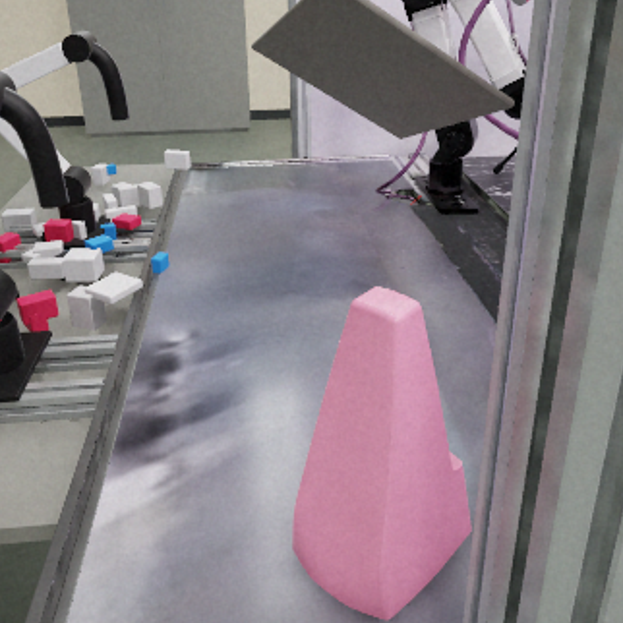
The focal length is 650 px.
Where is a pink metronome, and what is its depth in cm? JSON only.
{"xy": [387, 459], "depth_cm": 41.0}
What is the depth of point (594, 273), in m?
0.184
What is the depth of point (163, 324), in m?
0.805
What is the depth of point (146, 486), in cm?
55.3
